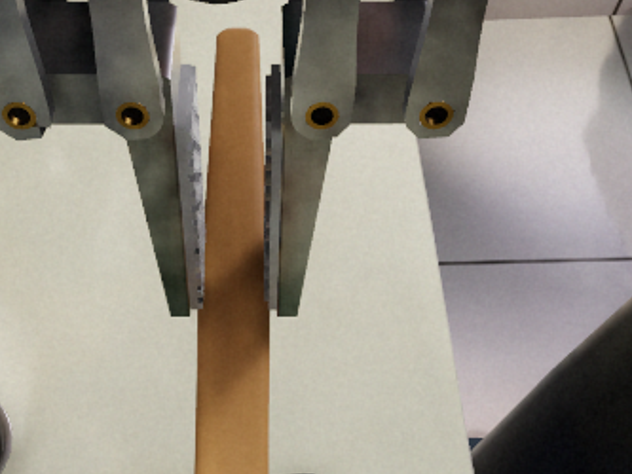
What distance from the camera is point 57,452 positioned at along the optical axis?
307 millimetres

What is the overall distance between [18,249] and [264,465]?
20.7cm

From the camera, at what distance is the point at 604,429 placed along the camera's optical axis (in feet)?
1.004

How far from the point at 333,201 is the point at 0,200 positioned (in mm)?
140

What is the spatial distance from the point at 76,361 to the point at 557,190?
1.106m

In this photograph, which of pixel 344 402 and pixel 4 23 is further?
pixel 344 402

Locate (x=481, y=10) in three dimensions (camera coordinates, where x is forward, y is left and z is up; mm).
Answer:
(146, -26, 36)

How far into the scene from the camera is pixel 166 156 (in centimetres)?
17.0

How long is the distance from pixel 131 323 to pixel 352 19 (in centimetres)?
21.8

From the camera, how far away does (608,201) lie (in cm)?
133.1

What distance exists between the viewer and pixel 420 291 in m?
0.356

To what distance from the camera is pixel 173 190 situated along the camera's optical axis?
17.6 cm

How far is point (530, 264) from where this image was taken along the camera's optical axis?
1.262 m

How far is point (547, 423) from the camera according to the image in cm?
34.1

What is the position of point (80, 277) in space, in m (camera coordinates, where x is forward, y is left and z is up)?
(0.348, 0.094, -0.016)

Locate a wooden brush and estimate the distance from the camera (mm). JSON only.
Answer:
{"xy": [230, 423], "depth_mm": 188}
